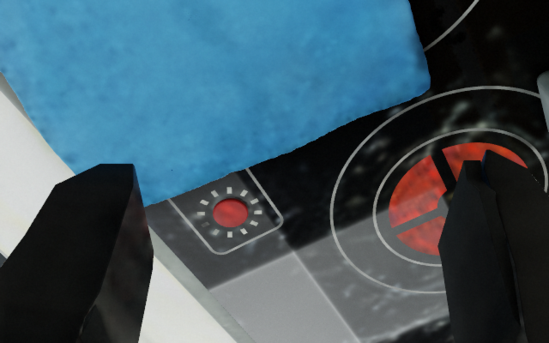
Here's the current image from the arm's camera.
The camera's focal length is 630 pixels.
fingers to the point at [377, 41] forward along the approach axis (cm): 7.3
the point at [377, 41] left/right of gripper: right
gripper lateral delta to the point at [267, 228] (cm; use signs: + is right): -0.6
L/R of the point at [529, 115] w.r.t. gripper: right
